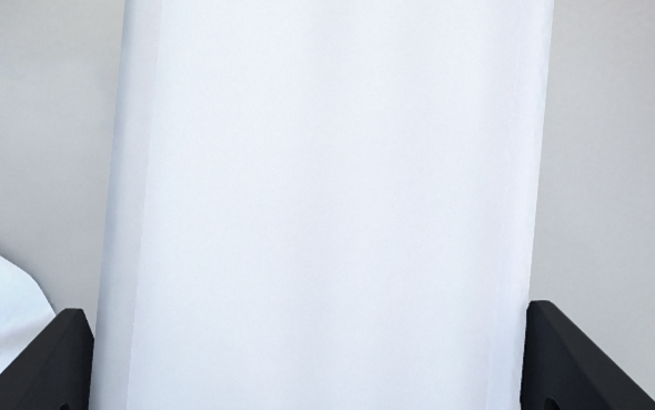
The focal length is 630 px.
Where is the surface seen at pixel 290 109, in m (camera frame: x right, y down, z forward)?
(-0.006, -0.015, 0.099)

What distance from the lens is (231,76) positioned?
0.099m

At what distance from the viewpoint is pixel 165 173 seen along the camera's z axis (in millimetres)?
98

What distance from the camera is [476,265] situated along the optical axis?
3.99 inches

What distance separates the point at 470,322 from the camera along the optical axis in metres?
0.101

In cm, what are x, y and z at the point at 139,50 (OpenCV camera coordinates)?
(-3.0, -2.4, 9.8)

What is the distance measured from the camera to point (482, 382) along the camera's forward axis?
0.101m

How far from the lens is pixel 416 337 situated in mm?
100

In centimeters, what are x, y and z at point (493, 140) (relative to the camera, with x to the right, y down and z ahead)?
(2.7, -1.0, 10.2)

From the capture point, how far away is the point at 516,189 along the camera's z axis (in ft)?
0.336

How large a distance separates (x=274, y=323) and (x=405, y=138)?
36 millimetres

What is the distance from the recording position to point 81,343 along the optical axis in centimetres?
10.2

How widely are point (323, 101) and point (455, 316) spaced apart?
0.040 metres

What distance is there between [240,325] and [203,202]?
0.020 metres

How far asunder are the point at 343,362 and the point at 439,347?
0.051 ft

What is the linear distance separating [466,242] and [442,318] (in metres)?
0.013

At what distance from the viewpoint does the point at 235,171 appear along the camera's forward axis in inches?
3.88
